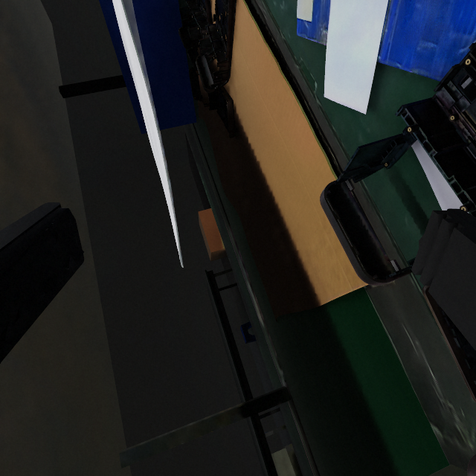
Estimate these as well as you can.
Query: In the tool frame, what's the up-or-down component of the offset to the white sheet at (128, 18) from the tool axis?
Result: 48 millimetres up
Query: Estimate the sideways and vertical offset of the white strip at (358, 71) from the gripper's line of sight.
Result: 81 millimetres right; 30 millimetres up
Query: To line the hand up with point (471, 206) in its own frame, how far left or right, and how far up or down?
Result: 101 millimetres right; 20 millimetres down
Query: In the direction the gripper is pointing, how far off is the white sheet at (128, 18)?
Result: 59 millimetres
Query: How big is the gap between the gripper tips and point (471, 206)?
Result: 122 millimetres
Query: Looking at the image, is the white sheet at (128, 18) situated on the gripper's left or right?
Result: left
